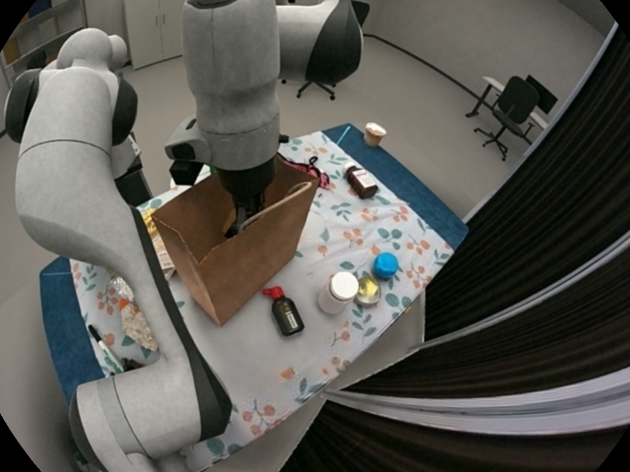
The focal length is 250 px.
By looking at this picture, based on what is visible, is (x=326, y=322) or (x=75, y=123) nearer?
(x=75, y=123)

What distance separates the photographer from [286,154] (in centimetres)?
74.2

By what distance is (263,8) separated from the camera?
13.0cm

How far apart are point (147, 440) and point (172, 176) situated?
0.273m

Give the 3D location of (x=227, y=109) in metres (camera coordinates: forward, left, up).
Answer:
(0.187, 0.075, 0.108)

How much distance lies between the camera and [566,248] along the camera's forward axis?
46.0 cm

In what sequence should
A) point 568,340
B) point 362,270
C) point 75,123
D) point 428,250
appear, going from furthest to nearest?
point 428,250
point 362,270
point 568,340
point 75,123

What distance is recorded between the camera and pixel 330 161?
75.9cm

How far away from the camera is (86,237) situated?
14.3 centimetres

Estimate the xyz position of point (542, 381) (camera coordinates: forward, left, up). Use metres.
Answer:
(0.184, -0.283, -0.184)

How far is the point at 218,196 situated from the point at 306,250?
0.879 feet

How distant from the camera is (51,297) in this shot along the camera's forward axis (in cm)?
36.5

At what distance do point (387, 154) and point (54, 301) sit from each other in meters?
1.119

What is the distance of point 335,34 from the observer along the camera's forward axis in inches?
7.63

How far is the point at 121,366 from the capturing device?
1.145ft

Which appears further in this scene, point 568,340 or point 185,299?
point 185,299

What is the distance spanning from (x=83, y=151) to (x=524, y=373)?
58.0cm
